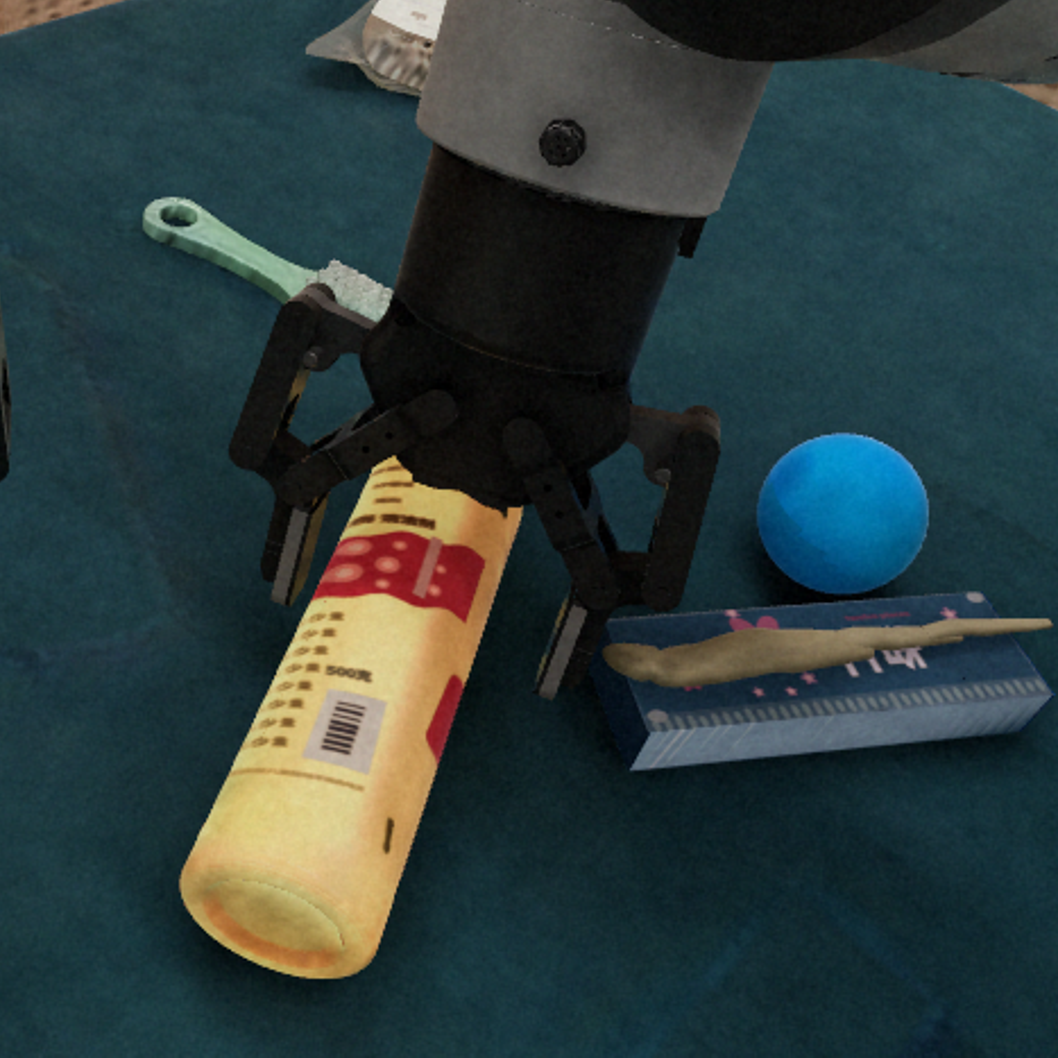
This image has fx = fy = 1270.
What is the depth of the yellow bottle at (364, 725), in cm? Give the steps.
Actual size: about 5.5 cm
Opposite edges: (270, 687), (439, 756)
Size in the image = sqrt((439 - 270)^2 + (756 - 687)^2) = 183 px
Distance = focal length * actual size / size in the image = 1270 * 5.5 / 183 = 38.2 cm
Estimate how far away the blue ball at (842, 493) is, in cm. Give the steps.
Actual size: about 6.1 cm
Opposite edges: (842, 435), (842, 593)
Size in the image = 593 - 435 = 158 px
Distance = focal length * actual size / size in the image = 1270 * 6.1 / 158 = 49.0 cm
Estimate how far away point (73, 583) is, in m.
0.461
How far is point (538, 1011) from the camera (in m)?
0.377
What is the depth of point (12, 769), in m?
0.406
